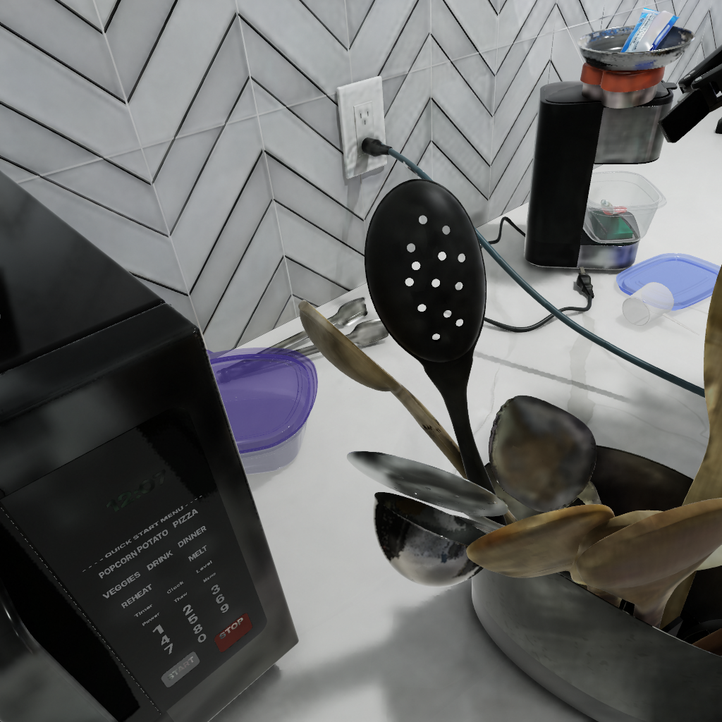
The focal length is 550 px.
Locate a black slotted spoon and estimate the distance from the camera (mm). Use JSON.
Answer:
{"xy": [450, 352], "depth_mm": 305}

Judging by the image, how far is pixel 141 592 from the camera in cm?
29.1

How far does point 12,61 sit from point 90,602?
1.602ft

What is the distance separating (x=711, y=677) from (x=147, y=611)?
0.307 metres

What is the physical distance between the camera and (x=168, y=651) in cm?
32.5

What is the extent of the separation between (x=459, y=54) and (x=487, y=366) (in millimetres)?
486

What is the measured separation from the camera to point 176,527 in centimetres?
28.8

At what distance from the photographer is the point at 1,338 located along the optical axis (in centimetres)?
25.2

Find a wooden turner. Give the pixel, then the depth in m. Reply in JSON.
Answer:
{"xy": [667, 548], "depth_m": 0.203}

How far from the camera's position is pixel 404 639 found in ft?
1.475

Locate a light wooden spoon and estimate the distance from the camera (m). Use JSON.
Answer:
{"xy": [335, 346], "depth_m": 0.285}

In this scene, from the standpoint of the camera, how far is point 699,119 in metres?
0.428

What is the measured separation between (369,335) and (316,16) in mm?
399

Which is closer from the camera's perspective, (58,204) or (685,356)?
(58,204)

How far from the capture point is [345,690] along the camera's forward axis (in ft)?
1.389

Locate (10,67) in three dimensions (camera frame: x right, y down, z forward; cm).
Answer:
(-31.9, -26.7, 50.0)

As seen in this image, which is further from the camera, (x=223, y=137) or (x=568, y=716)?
(x=223, y=137)

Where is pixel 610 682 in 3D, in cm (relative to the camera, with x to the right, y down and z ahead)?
(15.8, 20.3, 34.7)

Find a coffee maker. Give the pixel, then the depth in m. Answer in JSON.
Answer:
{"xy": [588, 125], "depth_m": 0.748}

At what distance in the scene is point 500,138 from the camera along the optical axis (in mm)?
976

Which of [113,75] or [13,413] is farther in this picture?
[113,75]
